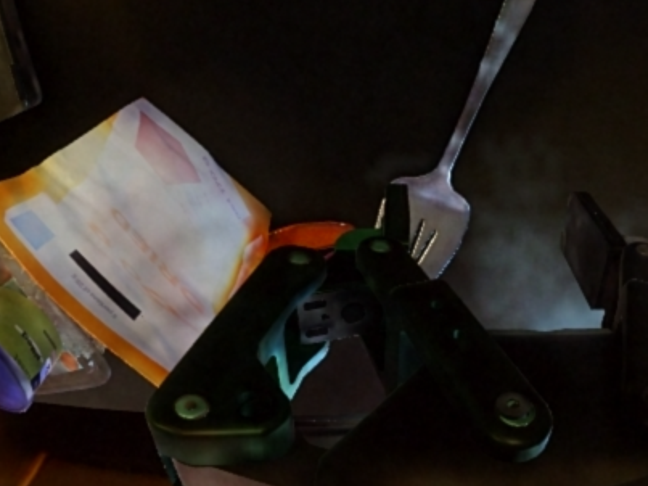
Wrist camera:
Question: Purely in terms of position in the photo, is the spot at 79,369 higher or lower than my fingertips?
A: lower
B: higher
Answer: A

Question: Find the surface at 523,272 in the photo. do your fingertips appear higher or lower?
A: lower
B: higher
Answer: B

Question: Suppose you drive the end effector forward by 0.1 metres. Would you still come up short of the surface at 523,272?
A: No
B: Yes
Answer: B

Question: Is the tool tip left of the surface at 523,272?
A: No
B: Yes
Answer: B

